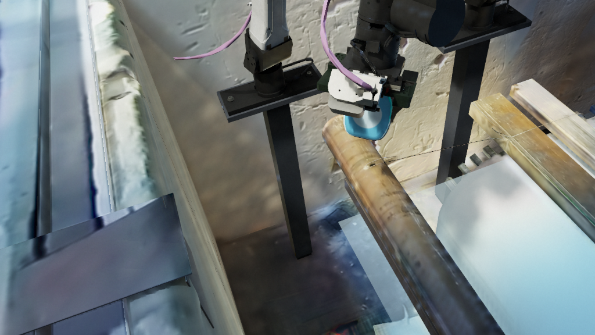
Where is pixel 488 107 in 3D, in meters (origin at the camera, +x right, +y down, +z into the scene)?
(0.406, -0.128, 1.037)

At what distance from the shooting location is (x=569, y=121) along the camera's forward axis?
3.242 feet

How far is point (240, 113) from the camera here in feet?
3.292

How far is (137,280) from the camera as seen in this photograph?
431 mm

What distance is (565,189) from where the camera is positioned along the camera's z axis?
2.848 ft

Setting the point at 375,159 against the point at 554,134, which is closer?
the point at 375,159

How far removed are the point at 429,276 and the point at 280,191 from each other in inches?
24.85

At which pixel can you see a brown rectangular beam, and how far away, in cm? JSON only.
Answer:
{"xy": [554, 171], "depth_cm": 89.9}

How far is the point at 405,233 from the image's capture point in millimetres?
767

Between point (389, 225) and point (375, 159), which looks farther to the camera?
point (375, 159)

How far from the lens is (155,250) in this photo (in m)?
0.451

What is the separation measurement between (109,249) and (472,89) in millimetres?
1028

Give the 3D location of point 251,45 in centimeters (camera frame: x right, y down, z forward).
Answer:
(-8.6, -22.9, 91.8)

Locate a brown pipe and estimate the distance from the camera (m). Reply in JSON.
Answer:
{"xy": [419, 265], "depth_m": 0.731}

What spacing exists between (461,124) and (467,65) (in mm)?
196

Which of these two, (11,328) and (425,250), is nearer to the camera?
(11,328)

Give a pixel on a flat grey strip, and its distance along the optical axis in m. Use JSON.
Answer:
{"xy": [114, 270], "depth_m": 0.441}

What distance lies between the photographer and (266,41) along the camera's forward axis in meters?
0.882

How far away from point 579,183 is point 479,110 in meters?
0.249

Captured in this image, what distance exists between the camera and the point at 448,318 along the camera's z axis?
0.673 metres
